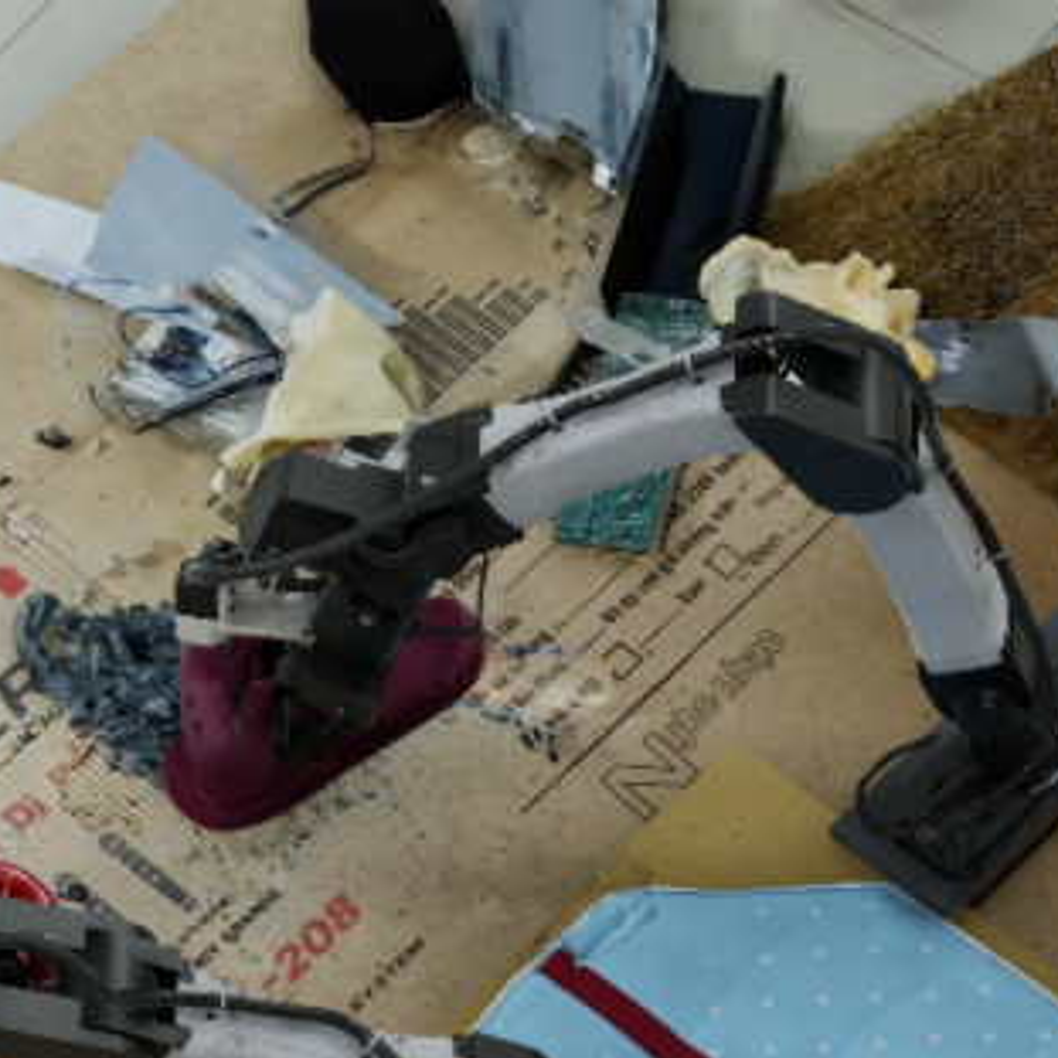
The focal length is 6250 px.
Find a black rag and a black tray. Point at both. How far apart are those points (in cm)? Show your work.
Black rag: at (369, 56), depth ≈ 440.5 cm
Black tray: at (665, 216), depth ≈ 432.0 cm
Offset across the image ≈ 23.1 cm
Depth offset = 440.5 - 432.0 = 8.5 cm
Total distance = sqrt(offset across the image^2 + depth offset^2) = sqrt(23.1^2 + 8.5^2) = 24.6 cm
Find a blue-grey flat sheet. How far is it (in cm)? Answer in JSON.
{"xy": [188, 256], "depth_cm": 429.3}
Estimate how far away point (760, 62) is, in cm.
438.3
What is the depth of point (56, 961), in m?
3.74
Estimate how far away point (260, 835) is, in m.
4.12
